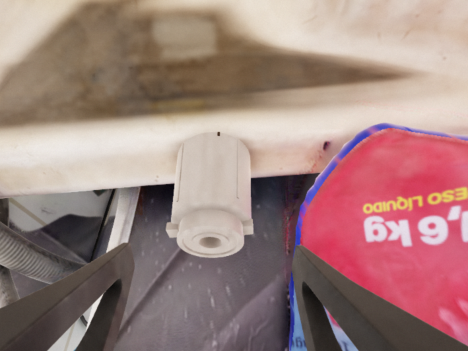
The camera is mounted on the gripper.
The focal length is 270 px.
point column 92, row 136 left-right offset relative to the gripper: left 3.2 inches
point column 334, row 119 alignment move from the gripper axis: right 2.9 inches, then up 1.6 inches
forward gap from fingertips along the tool axis to the plastic cylindrical fitting near column 218, row 191: 1.1 inches
offset to point column 169, row 265, gripper frame: left 1.5 inches, then down 2.8 inches, then forward 2.6 inches
forward distance from the jaw tips along the tool axis to point column 92, row 136: 3.2 inches
